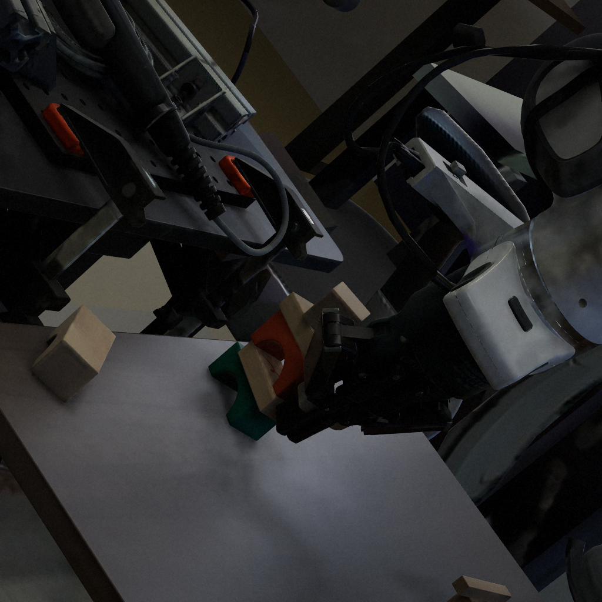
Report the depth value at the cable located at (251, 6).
Roughly 171.7 cm
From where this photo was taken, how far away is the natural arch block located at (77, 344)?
Roughly 112.1 cm
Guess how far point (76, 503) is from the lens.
Roughly 105.3 cm
